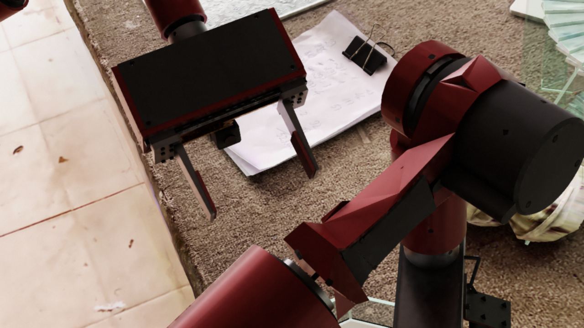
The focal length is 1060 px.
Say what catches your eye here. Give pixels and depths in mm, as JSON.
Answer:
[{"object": "black binder clip", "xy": [371, 59], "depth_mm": 1150}]

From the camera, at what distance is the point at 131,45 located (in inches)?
48.83

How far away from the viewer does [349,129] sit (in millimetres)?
1100

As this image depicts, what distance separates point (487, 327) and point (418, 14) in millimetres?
553

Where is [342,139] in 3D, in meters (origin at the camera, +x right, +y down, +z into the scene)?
(0.052, -0.025, 1.090)

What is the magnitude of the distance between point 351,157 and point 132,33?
0.34 metres

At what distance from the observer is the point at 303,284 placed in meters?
0.53

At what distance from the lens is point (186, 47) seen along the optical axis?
3.121 feet

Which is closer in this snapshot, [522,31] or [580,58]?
[580,58]

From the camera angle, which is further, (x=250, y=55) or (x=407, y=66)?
(x=250, y=55)

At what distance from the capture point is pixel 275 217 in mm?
1025

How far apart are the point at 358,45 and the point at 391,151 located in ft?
1.77

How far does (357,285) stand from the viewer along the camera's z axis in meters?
0.56

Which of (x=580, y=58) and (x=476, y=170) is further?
(x=580, y=58)

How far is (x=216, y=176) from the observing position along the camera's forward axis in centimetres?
107.3

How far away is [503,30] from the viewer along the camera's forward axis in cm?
118.5

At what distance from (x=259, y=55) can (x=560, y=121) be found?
0.45 meters

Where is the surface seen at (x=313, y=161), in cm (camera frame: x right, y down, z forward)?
(1.9, -0.3, 93.7)
